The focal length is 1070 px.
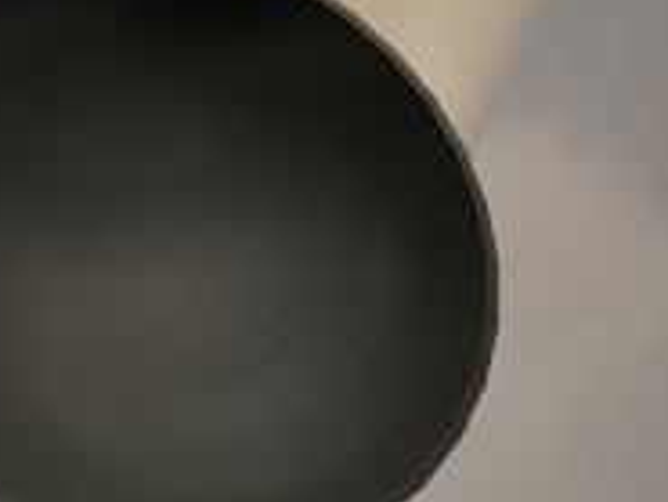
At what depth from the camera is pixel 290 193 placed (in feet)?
0.58

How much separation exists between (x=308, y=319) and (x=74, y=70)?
0.05 metres

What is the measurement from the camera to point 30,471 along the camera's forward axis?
0.14 metres

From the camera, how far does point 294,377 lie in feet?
0.54

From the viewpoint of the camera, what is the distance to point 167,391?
158 mm

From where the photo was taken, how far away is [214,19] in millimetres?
173

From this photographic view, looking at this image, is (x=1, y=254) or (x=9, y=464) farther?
(x=1, y=254)

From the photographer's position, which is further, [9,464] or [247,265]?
[247,265]

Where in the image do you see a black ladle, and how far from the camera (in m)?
(37, 236), 0.160 m

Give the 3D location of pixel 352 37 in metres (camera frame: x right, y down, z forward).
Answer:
(0.002, -0.033, 0.171)

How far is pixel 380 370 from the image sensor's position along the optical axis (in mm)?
163

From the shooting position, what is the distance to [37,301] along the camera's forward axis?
0.16 meters

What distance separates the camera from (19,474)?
13.3 cm

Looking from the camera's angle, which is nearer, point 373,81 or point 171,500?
point 171,500

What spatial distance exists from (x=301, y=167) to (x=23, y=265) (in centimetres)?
4.8

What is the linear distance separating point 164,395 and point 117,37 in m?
0.06

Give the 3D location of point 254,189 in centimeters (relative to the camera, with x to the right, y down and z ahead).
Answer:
(-1.3, -1.0, 17.6)
